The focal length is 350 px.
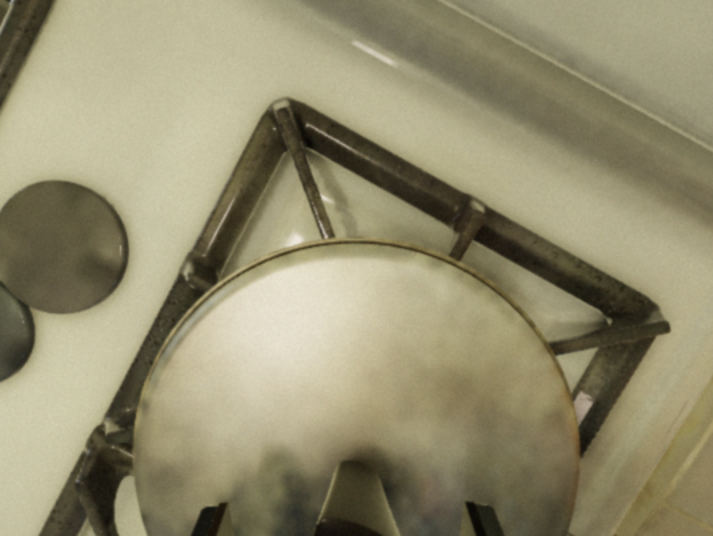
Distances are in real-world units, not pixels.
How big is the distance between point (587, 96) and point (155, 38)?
241mm

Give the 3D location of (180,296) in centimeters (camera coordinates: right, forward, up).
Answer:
(-10.3, 20.1, -1.7)

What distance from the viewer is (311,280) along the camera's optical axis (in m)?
0.116

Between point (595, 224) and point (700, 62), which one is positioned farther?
point (595, 224)

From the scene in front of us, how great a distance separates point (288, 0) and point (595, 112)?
0.589 feet

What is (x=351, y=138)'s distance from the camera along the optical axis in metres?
0.198

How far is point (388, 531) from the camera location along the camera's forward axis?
0.282 ft

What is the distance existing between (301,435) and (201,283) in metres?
0.104

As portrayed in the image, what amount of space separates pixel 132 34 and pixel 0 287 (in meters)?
0.169

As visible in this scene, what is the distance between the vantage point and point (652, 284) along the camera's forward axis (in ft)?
0.693

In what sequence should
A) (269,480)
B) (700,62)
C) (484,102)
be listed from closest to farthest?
(700,62) → (269,480) → (484,102)

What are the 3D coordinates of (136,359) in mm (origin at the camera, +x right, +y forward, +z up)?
(-130, 203, -54)

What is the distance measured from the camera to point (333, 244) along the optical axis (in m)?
0.121

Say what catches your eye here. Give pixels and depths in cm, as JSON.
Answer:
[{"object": "burner cap", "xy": [55, 262], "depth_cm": 20.2}, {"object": "burner grate", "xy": [101, 482], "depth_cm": 19.6}]

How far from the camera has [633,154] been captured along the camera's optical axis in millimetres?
195

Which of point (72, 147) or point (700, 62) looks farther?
point (72, 147)

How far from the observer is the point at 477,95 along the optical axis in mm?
201

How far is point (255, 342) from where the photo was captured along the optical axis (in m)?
0.115
